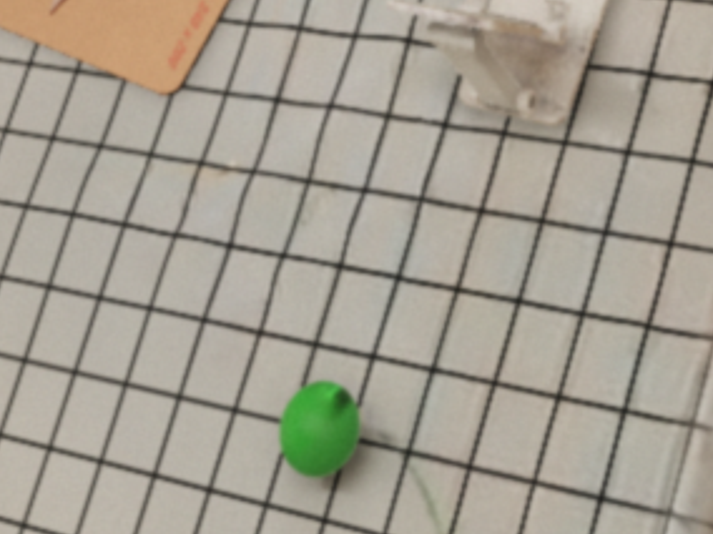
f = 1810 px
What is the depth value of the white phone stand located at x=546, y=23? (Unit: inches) Approximately 39.1 in.
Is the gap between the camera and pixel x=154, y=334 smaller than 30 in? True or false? False.
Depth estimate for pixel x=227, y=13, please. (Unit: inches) Approximately 44.8 in.
